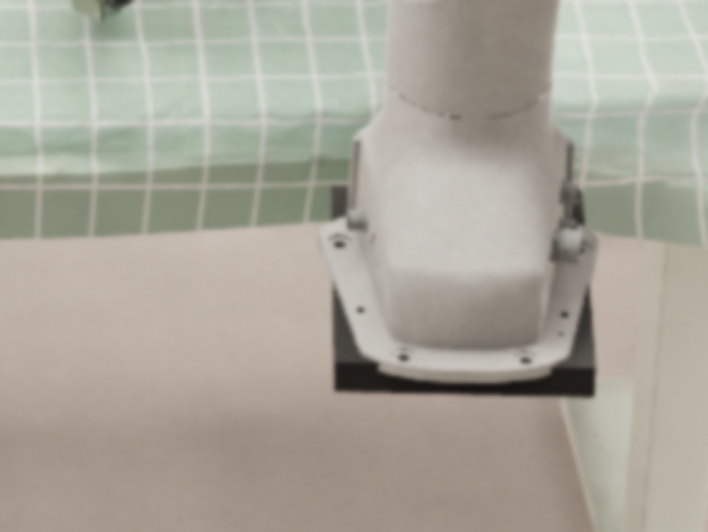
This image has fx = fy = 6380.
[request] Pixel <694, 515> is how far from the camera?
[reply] Maybe 5.07 m.
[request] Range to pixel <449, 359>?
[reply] Its depth is about 4.16 m.
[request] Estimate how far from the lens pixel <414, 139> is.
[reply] Its depth is about 4.17 m.
